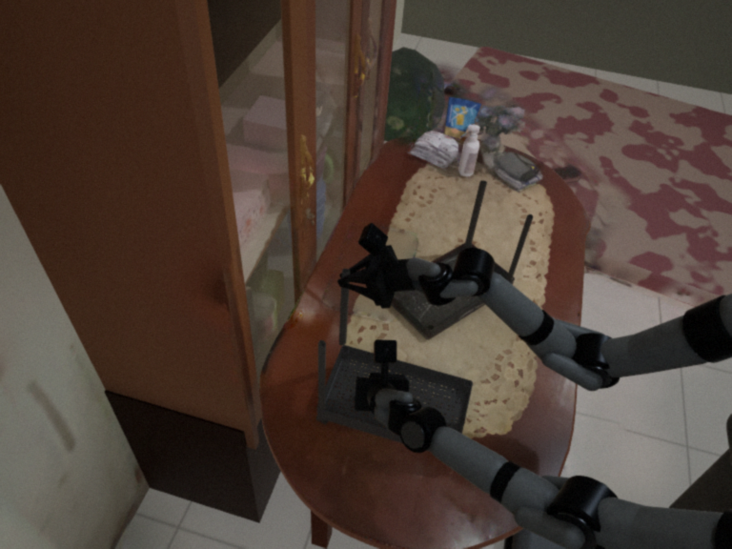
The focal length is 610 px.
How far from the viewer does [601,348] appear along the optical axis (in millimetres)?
1056

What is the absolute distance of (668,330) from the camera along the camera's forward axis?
3.151 ft

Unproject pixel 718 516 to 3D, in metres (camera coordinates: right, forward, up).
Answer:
(0.412, 0.718, -0.282)

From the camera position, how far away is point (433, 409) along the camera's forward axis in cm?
104.2

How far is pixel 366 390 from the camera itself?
3.853 feet

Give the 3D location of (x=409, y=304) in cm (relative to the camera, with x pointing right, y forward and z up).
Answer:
(10.4, 147.1, -7.2)

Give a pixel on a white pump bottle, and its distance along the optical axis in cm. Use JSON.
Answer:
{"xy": [469, 151], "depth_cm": 175.7}

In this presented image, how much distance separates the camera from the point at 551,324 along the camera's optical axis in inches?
41.64

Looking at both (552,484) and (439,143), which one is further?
(439,143)

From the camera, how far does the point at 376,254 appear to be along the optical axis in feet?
3.404

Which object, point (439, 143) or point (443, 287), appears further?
point (439, 143)

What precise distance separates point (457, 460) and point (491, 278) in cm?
29.5

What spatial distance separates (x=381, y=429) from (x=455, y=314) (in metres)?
0.391

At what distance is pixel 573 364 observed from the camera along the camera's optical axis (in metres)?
1.060

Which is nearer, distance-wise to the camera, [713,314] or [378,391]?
[713,314]

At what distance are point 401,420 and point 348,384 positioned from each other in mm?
260

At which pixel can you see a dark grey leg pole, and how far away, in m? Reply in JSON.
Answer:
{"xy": [477, 211], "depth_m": 1.487}

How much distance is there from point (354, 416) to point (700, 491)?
2.012 ft

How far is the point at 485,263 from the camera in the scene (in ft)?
3.295
